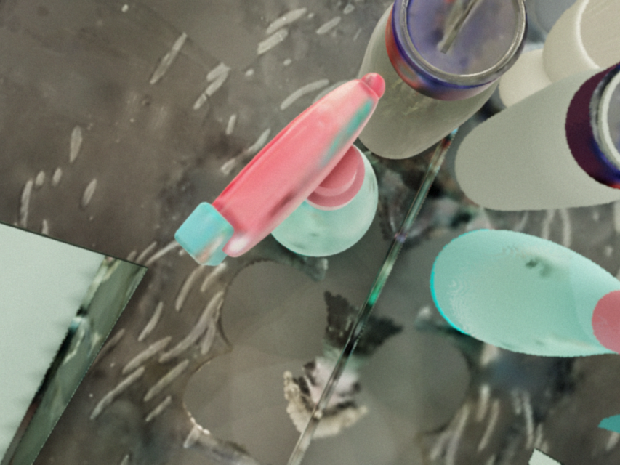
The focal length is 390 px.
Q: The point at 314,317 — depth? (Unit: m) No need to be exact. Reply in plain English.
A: Looks like 0.32 metres.
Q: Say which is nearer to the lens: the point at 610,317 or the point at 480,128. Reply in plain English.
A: I'd say the point at 610,317.
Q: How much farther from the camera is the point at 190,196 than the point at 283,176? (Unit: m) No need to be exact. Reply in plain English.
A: The point at 190,196 is farther by 0.20 metres.
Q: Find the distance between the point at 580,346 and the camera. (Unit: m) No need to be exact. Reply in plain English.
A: That's 0.10 metres.
